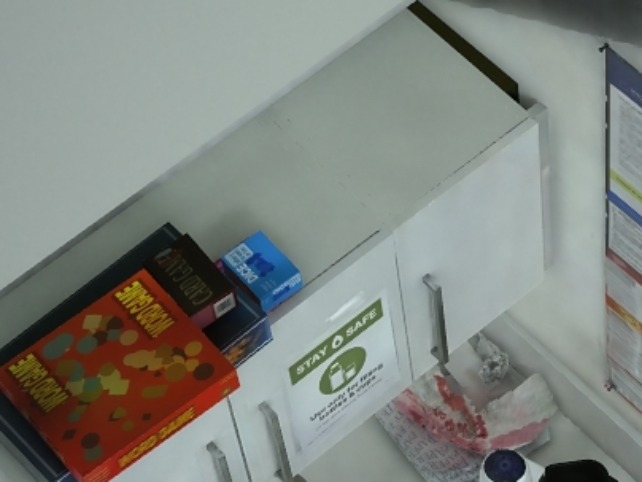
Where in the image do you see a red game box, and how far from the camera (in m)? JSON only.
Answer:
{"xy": [135, 379], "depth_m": 3.420}

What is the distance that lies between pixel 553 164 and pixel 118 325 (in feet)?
2.712

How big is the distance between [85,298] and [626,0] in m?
0.919

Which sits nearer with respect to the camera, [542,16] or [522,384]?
[542,16]

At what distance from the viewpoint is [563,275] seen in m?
4.141

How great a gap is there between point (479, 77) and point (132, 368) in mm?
787

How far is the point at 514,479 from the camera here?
3.850m

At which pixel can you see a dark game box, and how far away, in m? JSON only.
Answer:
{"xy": [212, 285], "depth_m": 3.498}

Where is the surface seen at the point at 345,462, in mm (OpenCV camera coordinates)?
(47, 419, 4510)

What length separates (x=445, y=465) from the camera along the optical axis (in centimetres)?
443.3

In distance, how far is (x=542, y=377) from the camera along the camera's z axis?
447.8cm

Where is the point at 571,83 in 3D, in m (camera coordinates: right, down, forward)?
(0.384, -0.242, 3.644)

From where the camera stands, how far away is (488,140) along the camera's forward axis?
3.743m

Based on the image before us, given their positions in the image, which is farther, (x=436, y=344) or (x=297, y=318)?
(x=436, y=344)

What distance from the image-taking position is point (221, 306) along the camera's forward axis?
11.499 feet

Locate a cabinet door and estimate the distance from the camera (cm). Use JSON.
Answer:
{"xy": [479, 223], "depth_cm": 383.6}

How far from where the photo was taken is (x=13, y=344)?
139.24 inches

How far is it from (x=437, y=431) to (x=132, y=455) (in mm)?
1121

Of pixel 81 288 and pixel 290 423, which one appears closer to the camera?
pixel 81 288

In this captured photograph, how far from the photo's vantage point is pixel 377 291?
374.9 centimetres
